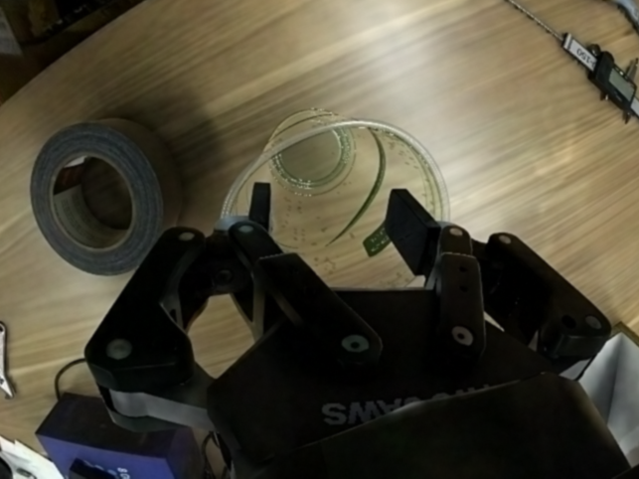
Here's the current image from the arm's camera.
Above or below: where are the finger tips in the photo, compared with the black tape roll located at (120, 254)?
Above.
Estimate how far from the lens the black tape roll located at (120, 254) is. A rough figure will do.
29 cm.
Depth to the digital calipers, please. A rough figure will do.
26 cm.
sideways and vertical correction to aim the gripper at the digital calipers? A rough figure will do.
29 cm to the right, 6 cm up.
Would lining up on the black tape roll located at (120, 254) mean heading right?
No.
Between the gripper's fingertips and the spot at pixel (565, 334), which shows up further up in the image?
The gripper's fingertips.
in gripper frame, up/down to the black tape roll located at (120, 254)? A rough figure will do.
9 cm down.
